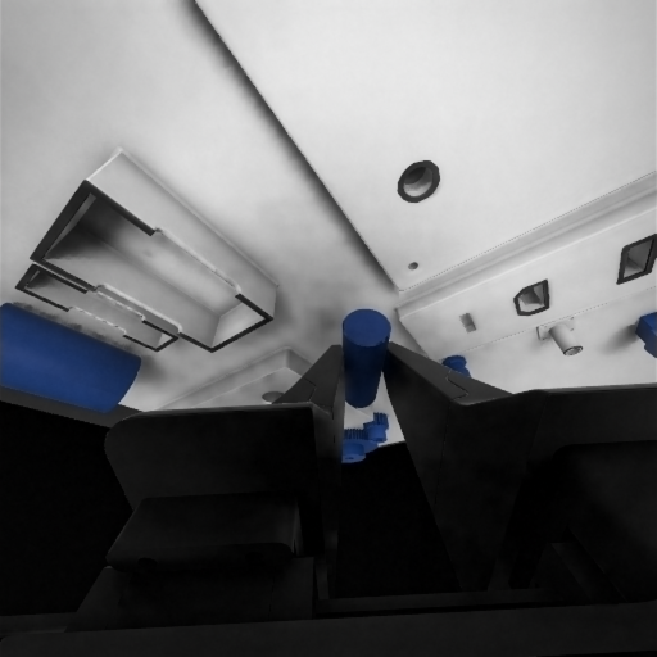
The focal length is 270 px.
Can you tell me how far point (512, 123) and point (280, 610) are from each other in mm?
109

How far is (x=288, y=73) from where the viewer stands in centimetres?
6.3

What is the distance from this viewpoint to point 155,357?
16.3 centimetres

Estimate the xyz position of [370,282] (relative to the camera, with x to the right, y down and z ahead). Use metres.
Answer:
(0.019, -0.020, 0.123)

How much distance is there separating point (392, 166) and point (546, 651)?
0.092 metres

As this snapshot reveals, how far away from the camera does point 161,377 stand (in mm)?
182

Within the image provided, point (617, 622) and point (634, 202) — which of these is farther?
point (634, 202)

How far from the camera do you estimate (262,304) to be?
0.352ft

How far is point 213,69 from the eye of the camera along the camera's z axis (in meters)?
0.067

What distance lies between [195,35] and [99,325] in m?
0.132

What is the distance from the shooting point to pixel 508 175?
0.082 meters

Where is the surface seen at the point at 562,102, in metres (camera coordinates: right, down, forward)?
(0.058, -0.056, 0.068)

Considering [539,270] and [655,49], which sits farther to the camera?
[539,270]

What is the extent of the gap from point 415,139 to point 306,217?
0.041m

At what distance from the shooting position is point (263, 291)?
0.365ft

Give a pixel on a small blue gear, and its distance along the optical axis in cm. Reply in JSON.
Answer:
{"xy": [376, 433], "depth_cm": 23.4}

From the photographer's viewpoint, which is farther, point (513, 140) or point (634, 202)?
point (634, 202)

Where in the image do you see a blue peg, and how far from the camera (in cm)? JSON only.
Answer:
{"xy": [366, 358], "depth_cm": 9.2}

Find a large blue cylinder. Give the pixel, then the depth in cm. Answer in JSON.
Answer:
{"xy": [77, 376], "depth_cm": 12.7}

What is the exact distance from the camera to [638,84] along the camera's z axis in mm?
66
